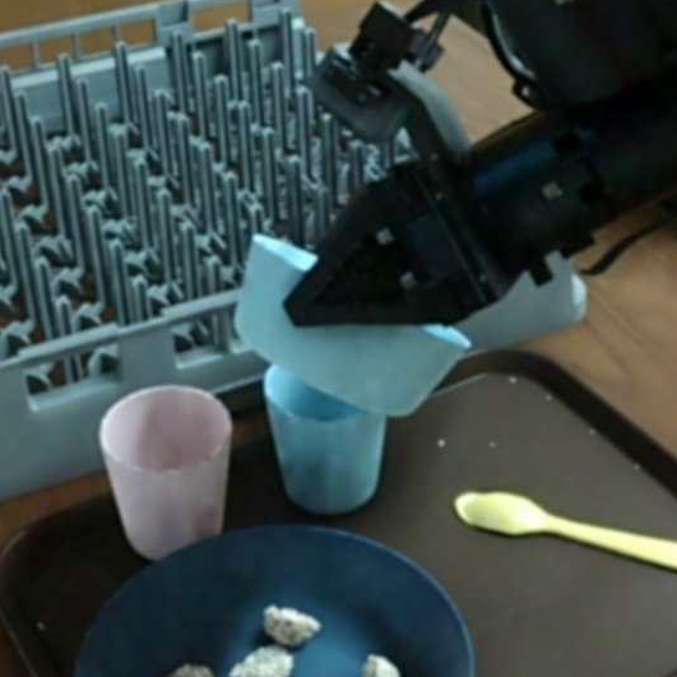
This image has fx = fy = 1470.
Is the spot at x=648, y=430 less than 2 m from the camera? yes
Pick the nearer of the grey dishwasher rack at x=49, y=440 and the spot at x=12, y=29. It looks like the grey dishwasher rack at x=49, y=440 is nearer.
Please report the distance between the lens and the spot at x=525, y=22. 0.565 m or so.
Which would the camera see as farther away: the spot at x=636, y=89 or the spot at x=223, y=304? I'd go with the spot at x=223, y=304.
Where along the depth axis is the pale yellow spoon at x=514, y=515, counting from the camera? The camera is 0.903 m from the pale yellow spoon at x=514, y=515.
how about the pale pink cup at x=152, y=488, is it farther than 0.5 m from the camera yes
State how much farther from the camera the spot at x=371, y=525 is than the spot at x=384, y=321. Around 0.263 m, I think.
